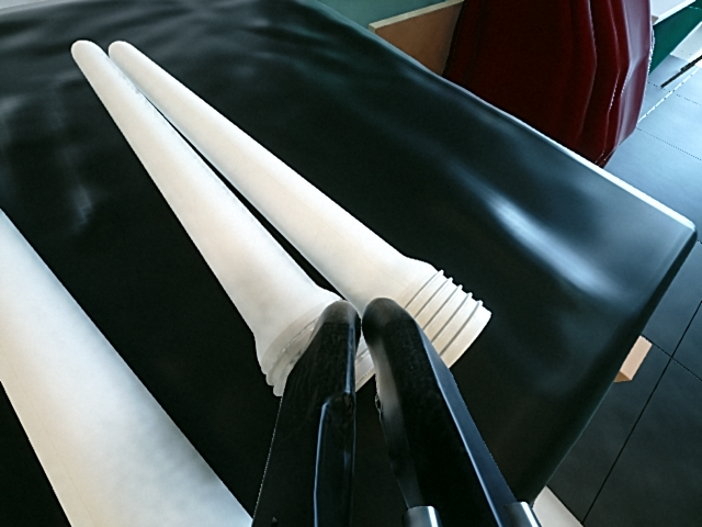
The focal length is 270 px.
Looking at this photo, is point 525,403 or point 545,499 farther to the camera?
point 545,499

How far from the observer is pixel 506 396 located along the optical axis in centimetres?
14.8

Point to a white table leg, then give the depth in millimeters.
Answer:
(248, 250), 137 millimeters

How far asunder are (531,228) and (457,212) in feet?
0.189

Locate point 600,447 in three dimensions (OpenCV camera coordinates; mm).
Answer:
(718, 529, 770)

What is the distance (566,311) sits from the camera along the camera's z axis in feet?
0.577

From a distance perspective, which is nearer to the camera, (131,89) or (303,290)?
(303,290)

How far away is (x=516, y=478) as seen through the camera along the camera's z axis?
130mm

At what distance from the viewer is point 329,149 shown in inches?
9.61

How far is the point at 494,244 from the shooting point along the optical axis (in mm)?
200

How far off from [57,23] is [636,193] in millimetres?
675

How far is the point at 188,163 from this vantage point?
0.569 ft

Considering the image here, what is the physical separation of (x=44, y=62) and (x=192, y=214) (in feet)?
1.121

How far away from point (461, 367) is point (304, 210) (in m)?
0.129

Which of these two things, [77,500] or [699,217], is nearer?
[77,500]

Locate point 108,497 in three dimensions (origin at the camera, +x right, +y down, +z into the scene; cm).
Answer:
(-8.1, 7.8, 8.9)

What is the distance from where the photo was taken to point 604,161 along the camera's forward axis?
1005 mm

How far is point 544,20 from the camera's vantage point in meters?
0.743
